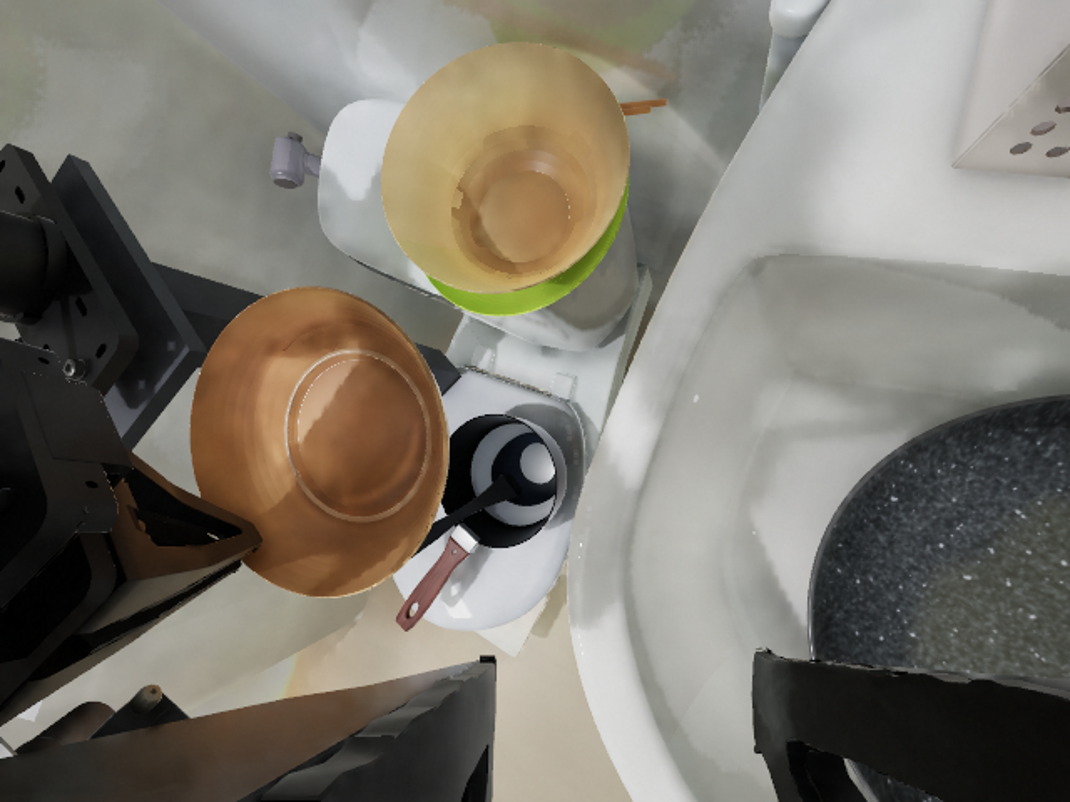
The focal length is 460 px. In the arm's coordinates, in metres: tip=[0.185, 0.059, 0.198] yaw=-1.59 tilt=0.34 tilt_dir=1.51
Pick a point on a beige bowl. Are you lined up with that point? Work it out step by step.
Beige bowl: pixel (515, 151)
Going straight down, the gripper lands at: (675, 513)
Offset right in the image ~ -0.124 m
Offset up in the image ~ 0.274 m
Image right, in the arm's axes = (cos(yaw), sin(yaw)) = (cos(-1.59), sin(-1.59)) = (-0.019, -1.000)
Image up, in the arm's axes = (-sin(yaw), cos(yaw)) = (1.000, -0.019)
Move = offset right * image right + offset up * image up = -0.124 * (-0.019, -1.000) + 0.274 * (1.000, -0.019) = (0.276, 0.119) m
Target = tip + move = (0.185, 0.059) + (0.276, 0.119) = (0.461, 0.178) m
Length of the move = sqrt(0.276**2 + 0.119**2) = 0.301 m
Lined up (within 0.02 m)? 0.301 >= 0.02, so no
